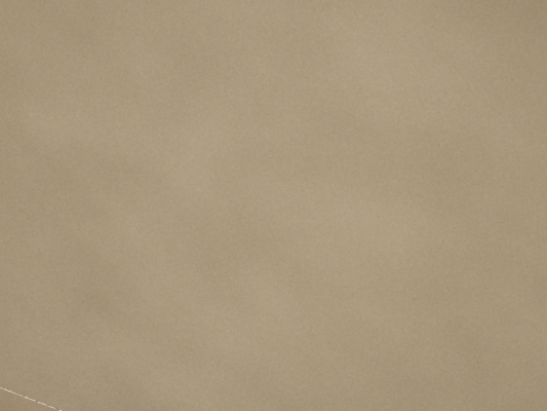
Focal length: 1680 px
Prompt: what is distance of the spot at pixel (145,133) to the camera
Response: Its depth is about 18.8 inches.

Prompt: Is the camera closer to the spot at pixel (122,389) than to the spot at pixel (76,43)?
Response: no

Prompt: Do you think the spot at pixel (148,227) or the spot at pixel (489,0) is closer to the camera?
Response: The spot at pixel (489,0) is closest.

Prompt: Give me the range from the camera to the spot at pixel (167,222).
Response: I'd say 19.7 inches.

